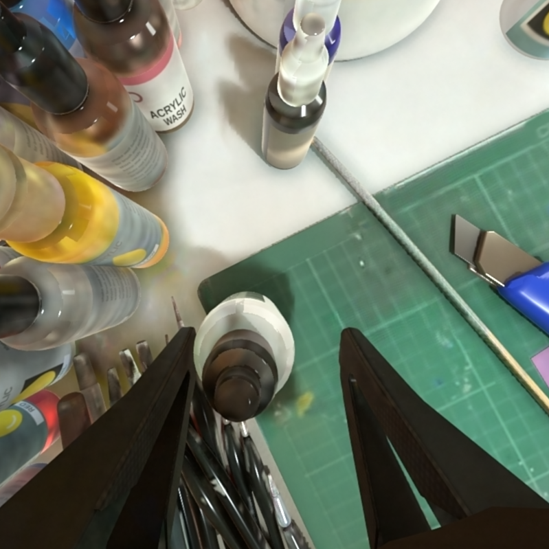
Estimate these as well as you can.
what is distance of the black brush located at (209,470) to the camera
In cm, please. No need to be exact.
About 13 centimeters
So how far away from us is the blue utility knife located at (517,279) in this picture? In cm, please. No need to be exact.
About 15 centimeters
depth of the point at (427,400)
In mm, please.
About 153 millimeters
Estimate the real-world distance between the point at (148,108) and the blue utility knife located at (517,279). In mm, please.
About 196 millimeters
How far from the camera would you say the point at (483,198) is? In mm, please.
About 155 millimeters
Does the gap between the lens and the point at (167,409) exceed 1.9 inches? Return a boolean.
True
